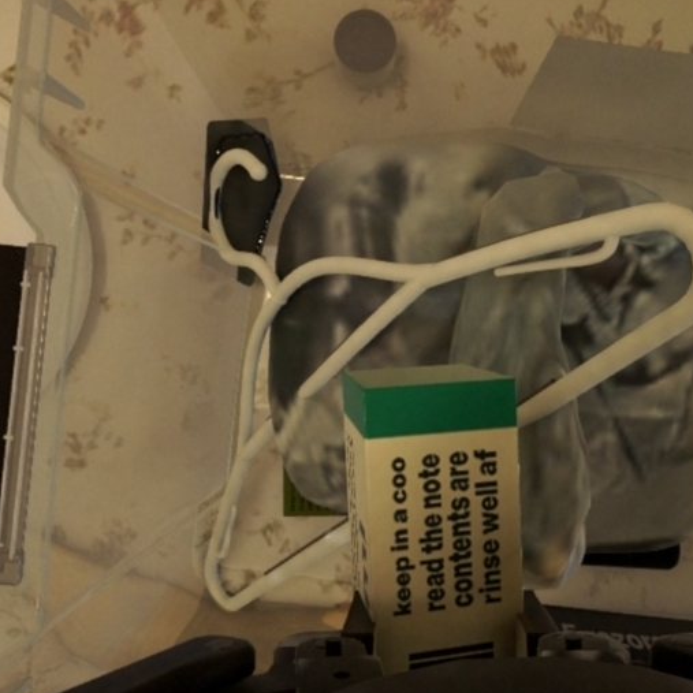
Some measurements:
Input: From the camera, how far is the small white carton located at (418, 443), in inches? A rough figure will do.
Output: 6
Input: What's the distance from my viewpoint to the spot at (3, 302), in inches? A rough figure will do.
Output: 11
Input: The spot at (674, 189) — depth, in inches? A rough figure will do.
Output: 18
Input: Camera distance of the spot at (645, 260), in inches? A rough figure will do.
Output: 18
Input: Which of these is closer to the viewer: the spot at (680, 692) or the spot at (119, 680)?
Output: spot at (680, 692)
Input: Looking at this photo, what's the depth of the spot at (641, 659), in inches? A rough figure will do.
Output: 18
